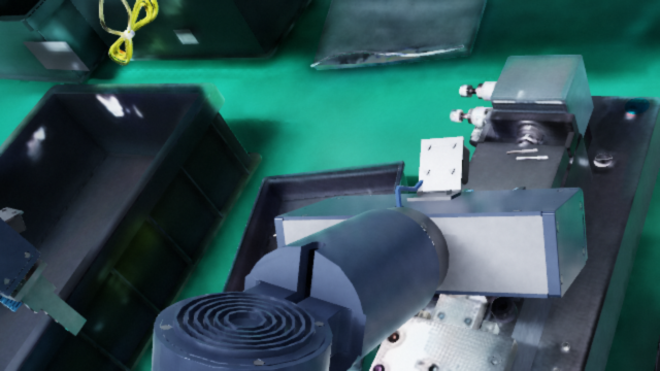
<question>The surface at (x=102, y=309) and the surface at (x=436, y=41): which one is nearer to the camera?</question>
<answer>the surface at (x=102, y=309)</answer>
<question>Guess how far the surface at (x=518, y=344) is from the lens. [inches]</question>
<answer>20.3 in</answer>
<question>Could you work out the distance between the surface at (x=90, y=32) and the surface at (x=436, y=41) in inches?</question>
<answer>27.2 in</answer>
<question>Camera distance of the surface at (x=190, y=178) in inches?</question>
<answer>32.6 in</answer>
<question>Tell me how far into the scene the surface at (x=90, y=32) sits, measured from the camera. [inches]</question>
<answer>51.3 in</answer>
<question>The surface at (x=459, y=297) — depth in inches?</question>
<answer>20.8 in</answer>
<question>Depth of the surface at (x=104, y=31) from the viewer in inches?</question>
<answer>49.2 in</answer>
